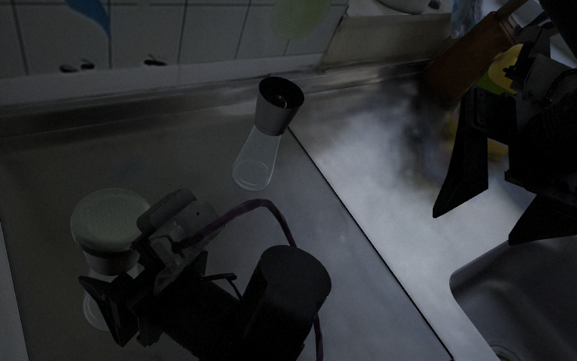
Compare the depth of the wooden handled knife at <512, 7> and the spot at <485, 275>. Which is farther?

The spot at <485, 275>.

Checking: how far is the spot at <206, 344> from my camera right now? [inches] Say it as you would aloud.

Thirteen inches.

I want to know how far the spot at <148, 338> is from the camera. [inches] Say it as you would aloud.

Thirteen inches.

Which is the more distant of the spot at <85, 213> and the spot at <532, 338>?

The spot at <532, 338>.

